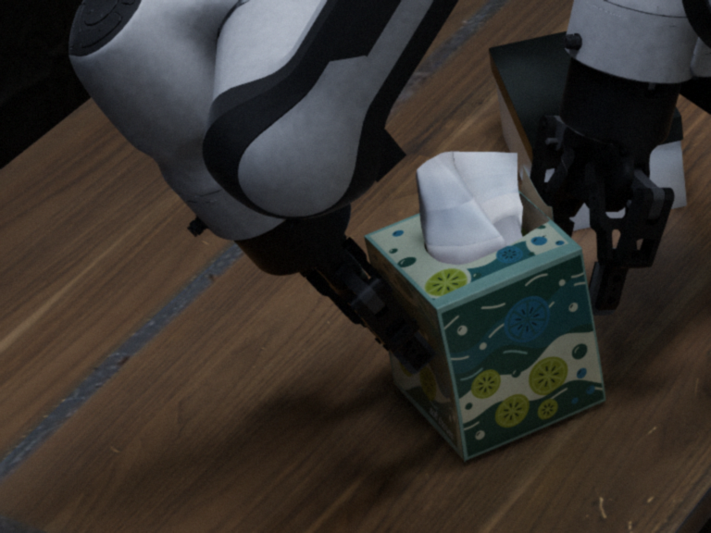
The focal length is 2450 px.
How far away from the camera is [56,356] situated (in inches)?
72.07

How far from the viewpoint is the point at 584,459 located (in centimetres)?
163.8

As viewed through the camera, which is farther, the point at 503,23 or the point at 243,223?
the point at 503,23

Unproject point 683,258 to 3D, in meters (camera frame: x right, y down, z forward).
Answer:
(0.243, -0.006, 1.810)

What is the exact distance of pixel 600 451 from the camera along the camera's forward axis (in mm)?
1643

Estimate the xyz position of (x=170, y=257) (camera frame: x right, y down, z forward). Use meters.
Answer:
(-0.145, -0.007, 1.917)

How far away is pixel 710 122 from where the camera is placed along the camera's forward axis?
6.419 feet

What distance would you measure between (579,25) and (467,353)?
227 mm

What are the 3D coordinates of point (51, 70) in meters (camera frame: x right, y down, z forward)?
(-0.260, -0.168, 2.096)

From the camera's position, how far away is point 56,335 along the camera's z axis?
6.081 feet

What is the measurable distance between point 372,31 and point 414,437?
1.473 ft

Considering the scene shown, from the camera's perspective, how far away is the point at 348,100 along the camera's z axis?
1.337 m

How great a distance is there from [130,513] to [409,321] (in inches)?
9.86

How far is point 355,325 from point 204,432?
15.1 cm

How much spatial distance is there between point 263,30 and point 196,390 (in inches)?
17.58

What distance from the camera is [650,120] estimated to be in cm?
160.2

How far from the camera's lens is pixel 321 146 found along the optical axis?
1350 millimetres

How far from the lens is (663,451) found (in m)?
1.633

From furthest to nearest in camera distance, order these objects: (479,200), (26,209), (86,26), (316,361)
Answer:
(26,209) → (316,361) → (479,200) → (86,26)

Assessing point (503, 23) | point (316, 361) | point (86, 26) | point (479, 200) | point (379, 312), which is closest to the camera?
point (86, 26)

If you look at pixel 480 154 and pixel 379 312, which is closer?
pixel 379 312

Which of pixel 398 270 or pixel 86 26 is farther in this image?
pixel 398 270

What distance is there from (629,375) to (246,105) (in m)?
0.466
